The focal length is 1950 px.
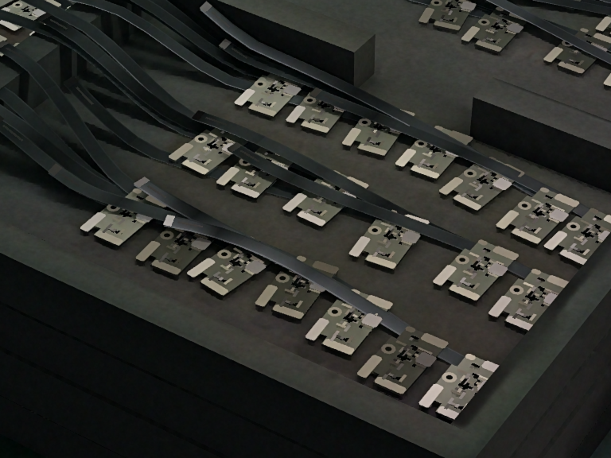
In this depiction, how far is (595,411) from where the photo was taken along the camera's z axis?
2.728ft

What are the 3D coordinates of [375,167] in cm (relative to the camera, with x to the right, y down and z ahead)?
(3.1, -2.8, 87.6)

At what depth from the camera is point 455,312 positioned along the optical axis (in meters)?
0.80

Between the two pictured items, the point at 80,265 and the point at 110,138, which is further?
the point at 110,138

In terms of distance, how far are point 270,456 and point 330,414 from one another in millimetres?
48

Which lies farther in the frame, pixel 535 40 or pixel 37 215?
pixel 535 40

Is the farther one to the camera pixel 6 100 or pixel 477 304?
pixel 6 100

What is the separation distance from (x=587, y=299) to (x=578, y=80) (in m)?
0.19

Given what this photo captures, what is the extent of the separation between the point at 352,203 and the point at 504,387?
0.15 metres

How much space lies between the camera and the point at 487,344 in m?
0.79

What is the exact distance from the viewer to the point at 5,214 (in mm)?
842

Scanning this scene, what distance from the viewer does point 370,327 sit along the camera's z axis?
788 mm

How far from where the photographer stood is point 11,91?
2.893 ft

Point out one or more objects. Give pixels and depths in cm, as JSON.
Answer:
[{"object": "flat strip", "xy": [252, 70], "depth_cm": 92.8}]

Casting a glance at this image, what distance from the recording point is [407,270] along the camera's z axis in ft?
2.69

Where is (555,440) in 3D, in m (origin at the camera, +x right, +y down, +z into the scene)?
(0.102, 0.086, 0.791)

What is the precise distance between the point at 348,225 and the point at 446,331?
0.08 m

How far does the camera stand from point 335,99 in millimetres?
902
